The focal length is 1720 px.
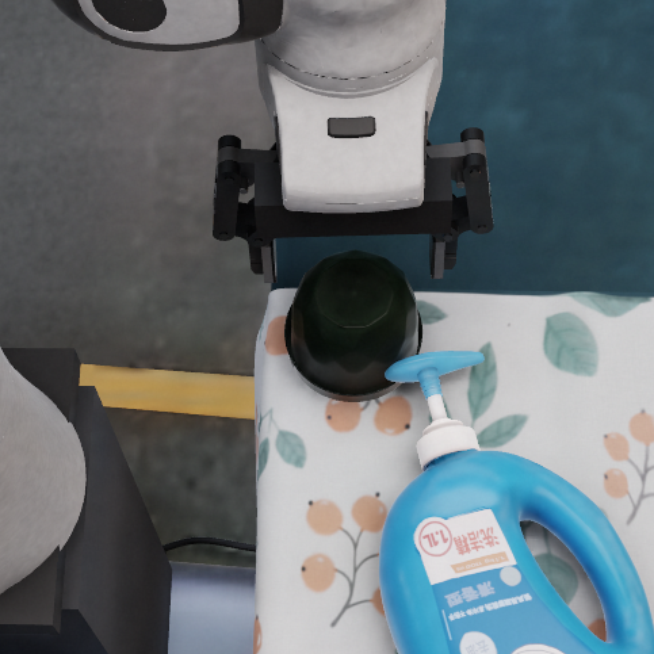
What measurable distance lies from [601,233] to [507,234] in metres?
0.059

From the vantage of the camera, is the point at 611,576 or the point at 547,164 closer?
the point at 611,576

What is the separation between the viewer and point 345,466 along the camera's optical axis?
1029mm

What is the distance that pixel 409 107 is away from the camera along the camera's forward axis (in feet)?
2.534

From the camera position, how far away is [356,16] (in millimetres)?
733

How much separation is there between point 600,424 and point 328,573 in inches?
7.34

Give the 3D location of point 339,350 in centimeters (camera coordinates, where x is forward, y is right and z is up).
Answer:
(99.6, 0.7, -1.3)

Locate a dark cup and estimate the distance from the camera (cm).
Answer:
(374, 316), 99.1 cm

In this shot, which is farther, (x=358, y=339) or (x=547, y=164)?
(x=547, y=164)

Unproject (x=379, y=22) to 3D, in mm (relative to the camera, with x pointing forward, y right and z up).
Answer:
(742, 23, 131)

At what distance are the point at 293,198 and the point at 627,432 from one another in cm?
35.2

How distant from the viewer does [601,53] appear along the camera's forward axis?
1139mm

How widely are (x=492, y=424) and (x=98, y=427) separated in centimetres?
24.4

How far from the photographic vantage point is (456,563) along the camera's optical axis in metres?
0.938

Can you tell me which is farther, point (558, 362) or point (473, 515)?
point (558, 362)

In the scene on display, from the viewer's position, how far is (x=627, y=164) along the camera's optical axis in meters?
1.107

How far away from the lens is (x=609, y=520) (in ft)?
3.325

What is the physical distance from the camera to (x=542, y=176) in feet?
3.626
